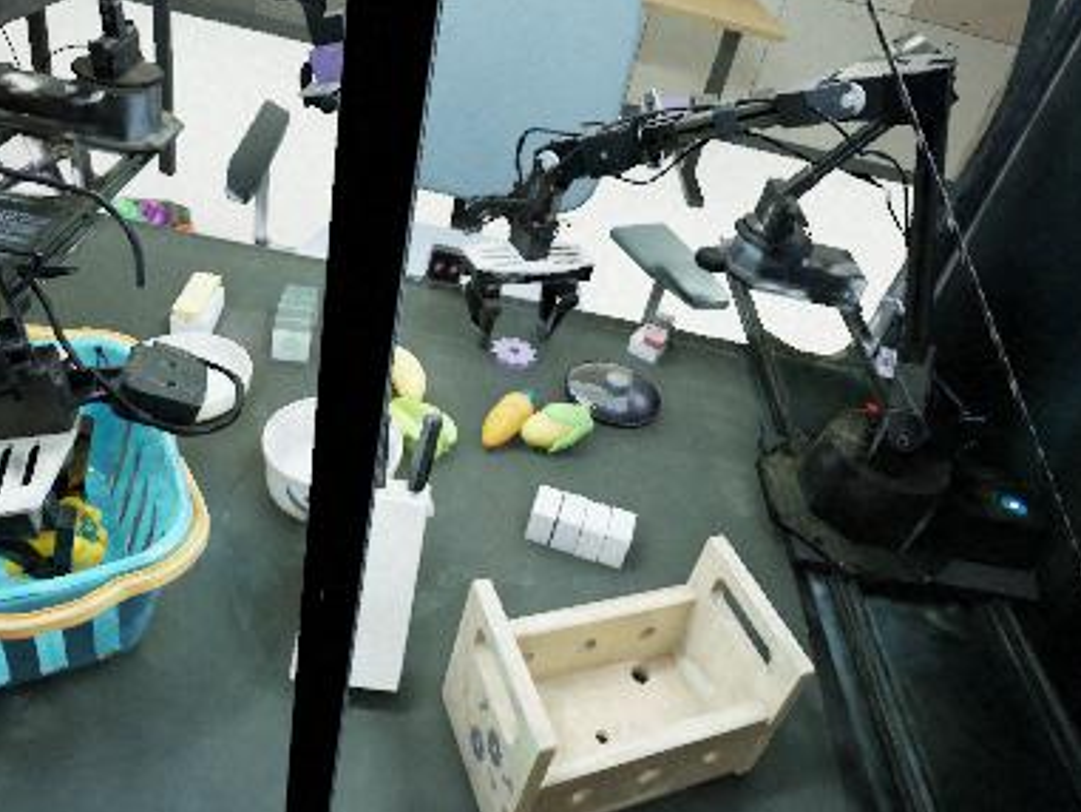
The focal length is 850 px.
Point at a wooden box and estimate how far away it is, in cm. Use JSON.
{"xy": [693, 651], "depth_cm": 67.4}
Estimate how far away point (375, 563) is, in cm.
59.0
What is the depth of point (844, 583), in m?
0.80
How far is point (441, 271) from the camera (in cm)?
106.4
